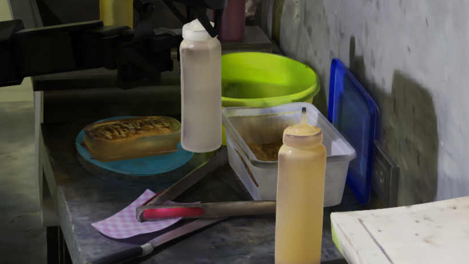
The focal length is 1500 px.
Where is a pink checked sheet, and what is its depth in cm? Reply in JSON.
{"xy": [115, 222], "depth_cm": 234.7}
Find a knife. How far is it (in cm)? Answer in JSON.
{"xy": [156, 242], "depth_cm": 228.0}
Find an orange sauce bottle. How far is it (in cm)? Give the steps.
Position in the image: (292, 238)
Edge pixels: (276, 202), (323, 204)
Apparent span = sqrt((323 - 276)^2 + (204 - 202)^2) = 47 px
True span: about 6.8 cm
Depth = focal length * true span / apparent span = 1500 * 6.8 / 47 = 217.0 cm
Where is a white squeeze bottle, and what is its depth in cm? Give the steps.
Position in the image: (203, 129)
Edge pixels: (200, 41), (201, 152)
Apparent span = sqrt((201 - 200)^2 + (152 - 41)^2) = 111 px
True span: about 18.1 cm
Depth = focal length * true span / apparent span = 1500 * 18.1 / 111 = 244.6 cm
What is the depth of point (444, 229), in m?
1.689
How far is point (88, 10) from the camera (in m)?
3.422
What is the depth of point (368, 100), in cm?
241.0
